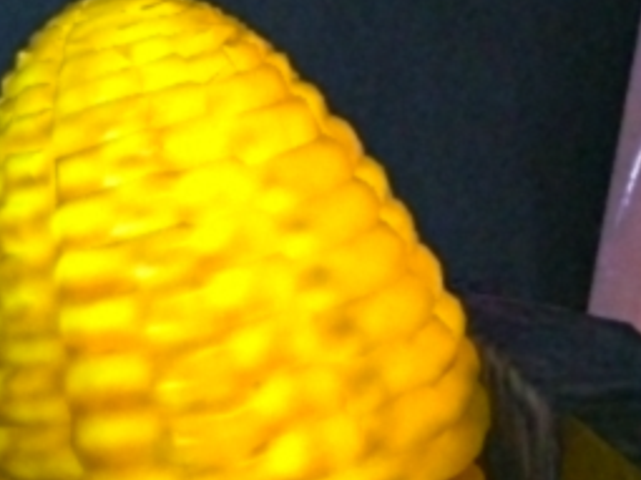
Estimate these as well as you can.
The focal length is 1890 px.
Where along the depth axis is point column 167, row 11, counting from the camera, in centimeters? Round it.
13 centimeters
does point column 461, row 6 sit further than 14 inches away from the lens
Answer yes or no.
No
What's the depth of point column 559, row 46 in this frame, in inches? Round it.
10 inches
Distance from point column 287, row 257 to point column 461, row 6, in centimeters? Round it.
13 centimeters
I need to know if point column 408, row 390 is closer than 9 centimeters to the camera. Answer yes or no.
No
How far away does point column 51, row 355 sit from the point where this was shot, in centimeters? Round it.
13 centimeters
